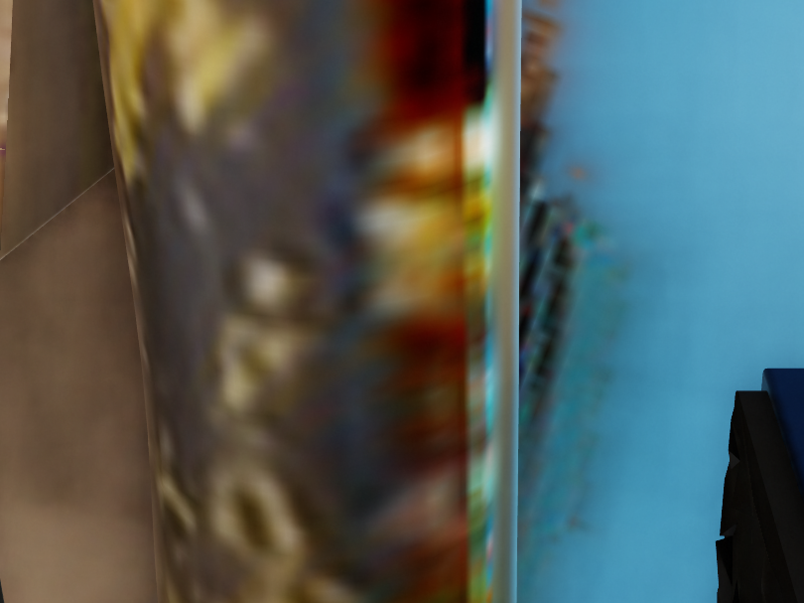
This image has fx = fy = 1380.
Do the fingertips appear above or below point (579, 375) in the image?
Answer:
below
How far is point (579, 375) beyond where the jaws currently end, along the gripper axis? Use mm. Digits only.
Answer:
32
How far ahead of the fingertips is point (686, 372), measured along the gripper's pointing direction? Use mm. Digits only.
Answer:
30
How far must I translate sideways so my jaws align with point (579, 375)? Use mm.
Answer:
right by 17
